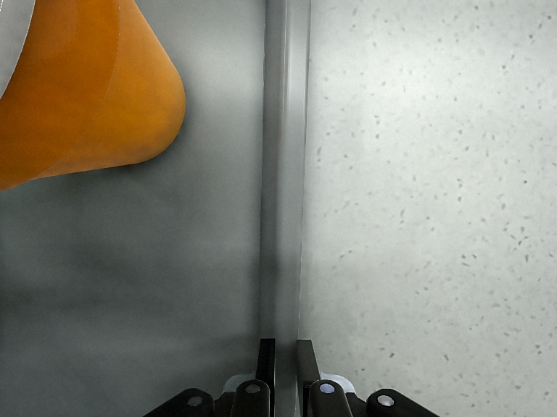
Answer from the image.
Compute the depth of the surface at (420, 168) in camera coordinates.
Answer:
6.3 inches
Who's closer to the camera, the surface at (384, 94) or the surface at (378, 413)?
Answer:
The surface at (378, 413)
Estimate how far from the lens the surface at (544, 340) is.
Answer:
6.7 inches
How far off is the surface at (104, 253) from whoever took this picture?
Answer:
6.3 inches
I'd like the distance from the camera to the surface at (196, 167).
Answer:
6.1 inches
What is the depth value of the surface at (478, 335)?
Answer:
6.7 inches
